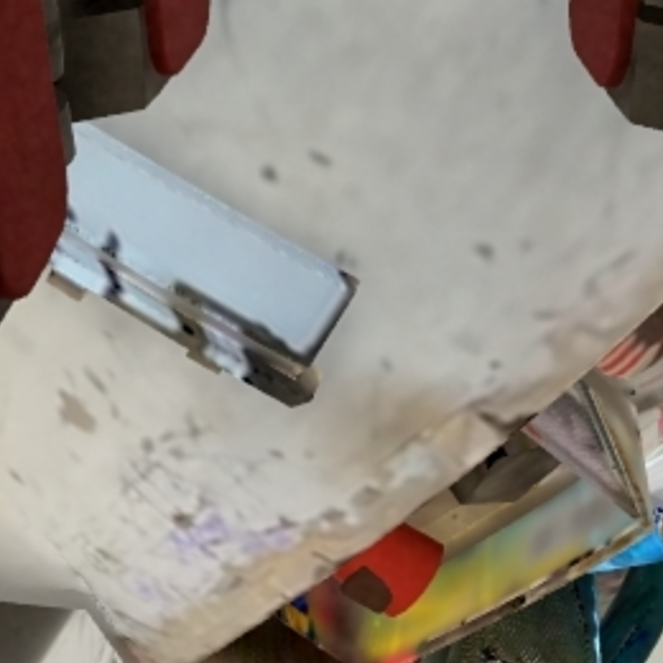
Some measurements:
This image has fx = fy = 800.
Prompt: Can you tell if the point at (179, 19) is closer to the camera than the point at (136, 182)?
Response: Yes.

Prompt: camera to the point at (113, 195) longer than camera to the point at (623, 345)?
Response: No.

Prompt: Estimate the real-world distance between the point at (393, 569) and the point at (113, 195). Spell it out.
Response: Twenty-six centimetres.

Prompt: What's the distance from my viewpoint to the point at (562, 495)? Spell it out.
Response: Thirty-six centimetres.

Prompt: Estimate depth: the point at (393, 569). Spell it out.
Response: Thirty-eight centimetres.

